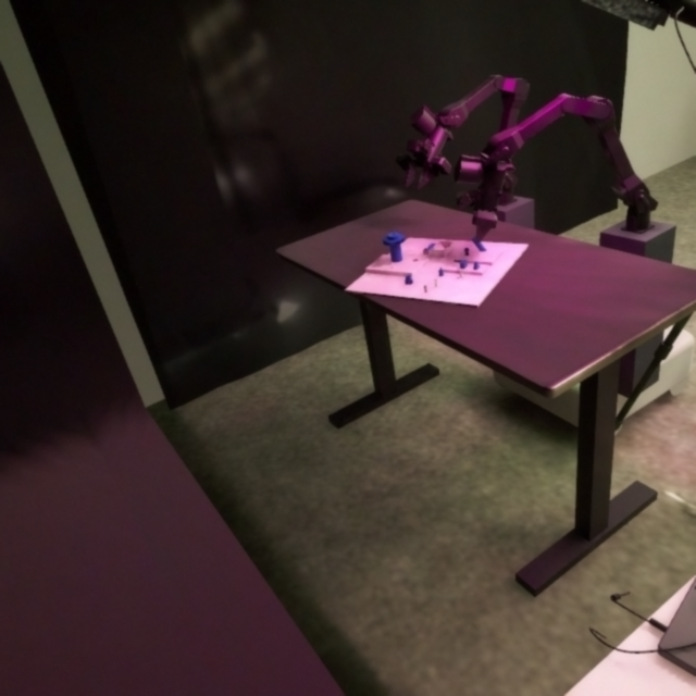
> Estimate the real-world distance between the task board at (498, 261) and pixel (387, 412).
[A] 95 cm
[B] 45 cm
[C] 203 cm
[D] 21 cm
[A]
> Could you work out the distance between pixel (265, 494) and pixel (619, 9)?
[A] 172 cm
[B] 281 cm
[A]
> In this image, is the task board at (498, 261) over 80 cm away from the camera?
[A] Yes
[B] No
[A]
> Pixel (387, 412) — depth?
[A] 695 cm
[B] 407 cm
[C] 1186 cm
[D] 238 cm
[D]
> Which one is closer up, pixel (619, 9) or pixel (501, 624)?
[A] pixel (619, 9)
[B] pixel (501, 624)
[A]
> distance camera pixel (419, 154)
[A] 43 cm
[B] 113 cm
[C] 182 cm
[D] 70 cm
[C]
> Estimate the camera's range to pixel (265, 494).
[A] 751 cm
[B] 320 cm
[C] 491 cm
[D] 209 cm
[D]
